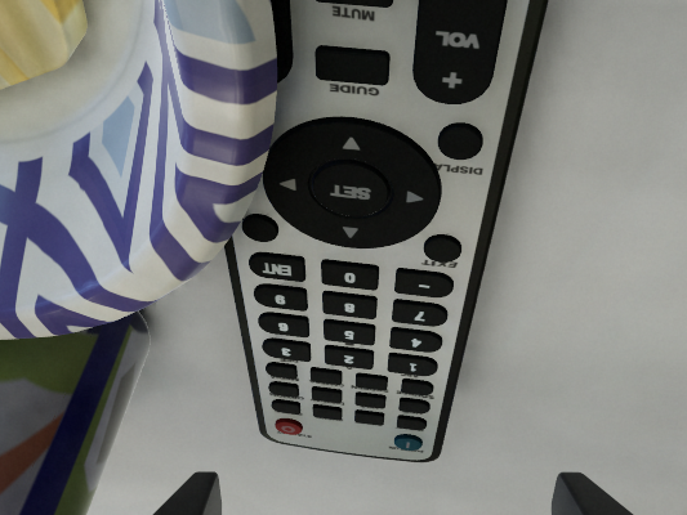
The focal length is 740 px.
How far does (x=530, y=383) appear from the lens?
19.9 cm

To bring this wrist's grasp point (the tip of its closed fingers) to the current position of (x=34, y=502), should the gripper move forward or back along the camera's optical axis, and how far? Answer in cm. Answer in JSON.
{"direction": "forward", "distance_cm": 2.5}

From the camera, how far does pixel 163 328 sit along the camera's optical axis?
205 mm

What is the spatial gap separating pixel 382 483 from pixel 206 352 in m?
0.09

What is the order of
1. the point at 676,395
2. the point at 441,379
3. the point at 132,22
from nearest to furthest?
1. the point at 132,22
2. the point at 441,379
3. the point at 676,395

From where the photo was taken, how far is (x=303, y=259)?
0.14 meters

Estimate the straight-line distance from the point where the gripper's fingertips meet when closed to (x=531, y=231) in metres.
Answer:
0.06

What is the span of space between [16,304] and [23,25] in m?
0.05

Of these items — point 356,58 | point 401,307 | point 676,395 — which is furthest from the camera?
point 676,395

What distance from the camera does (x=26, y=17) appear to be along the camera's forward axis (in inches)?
4.59

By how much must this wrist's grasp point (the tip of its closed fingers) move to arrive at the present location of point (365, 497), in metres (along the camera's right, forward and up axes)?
(0.000, 0.144, -0.049)

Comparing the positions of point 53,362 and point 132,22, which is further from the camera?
point 53,362

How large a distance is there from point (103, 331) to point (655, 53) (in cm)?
13.7

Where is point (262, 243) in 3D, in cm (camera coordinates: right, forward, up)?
(-1.5, 13.9, 0.3)

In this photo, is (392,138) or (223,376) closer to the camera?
(392,138)

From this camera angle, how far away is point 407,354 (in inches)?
6.31

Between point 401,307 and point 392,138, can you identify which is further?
point 401,307

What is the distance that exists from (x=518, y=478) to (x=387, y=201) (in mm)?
153

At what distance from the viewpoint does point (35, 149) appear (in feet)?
0.48

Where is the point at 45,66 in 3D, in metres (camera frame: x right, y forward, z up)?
(-0.050, 0.124, 0.032)

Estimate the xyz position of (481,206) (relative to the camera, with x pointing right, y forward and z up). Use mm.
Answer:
(23, 123, 8)

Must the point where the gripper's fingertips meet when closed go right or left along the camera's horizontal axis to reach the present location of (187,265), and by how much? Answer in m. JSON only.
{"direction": "left", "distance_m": 0.033}

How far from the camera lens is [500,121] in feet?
0.36

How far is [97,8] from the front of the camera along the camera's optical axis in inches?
4.93

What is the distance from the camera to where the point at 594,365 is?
188 millimetres

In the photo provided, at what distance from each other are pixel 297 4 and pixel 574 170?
0.07 meters

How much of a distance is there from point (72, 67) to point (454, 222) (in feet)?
0.25
